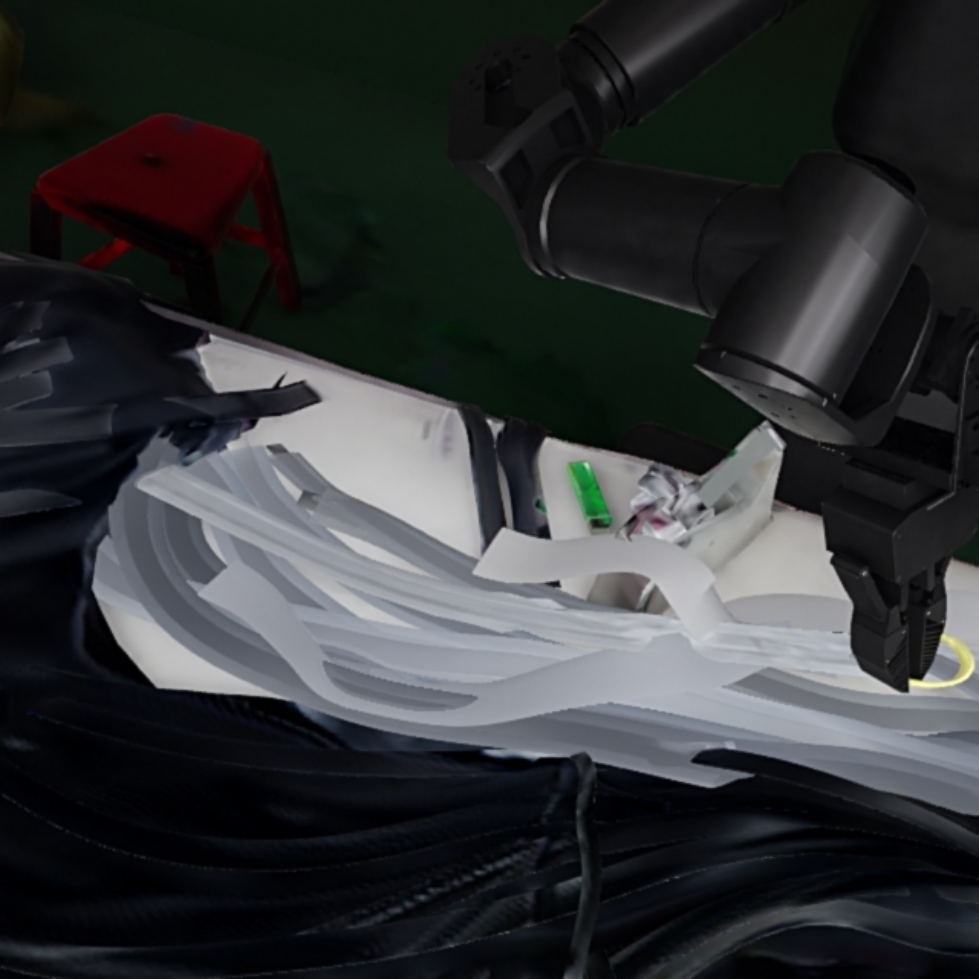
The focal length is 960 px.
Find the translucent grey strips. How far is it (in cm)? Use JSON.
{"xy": [479, 603], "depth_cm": 72.6}
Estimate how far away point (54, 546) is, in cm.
72.3
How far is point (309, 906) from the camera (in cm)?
59.8
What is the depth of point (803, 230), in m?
0.469
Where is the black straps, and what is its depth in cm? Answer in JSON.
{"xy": [522, 464], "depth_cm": 90.0}
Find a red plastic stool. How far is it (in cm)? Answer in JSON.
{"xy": [169, 195], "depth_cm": 158.3}
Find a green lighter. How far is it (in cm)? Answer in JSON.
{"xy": [586, 499], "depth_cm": 88.6}
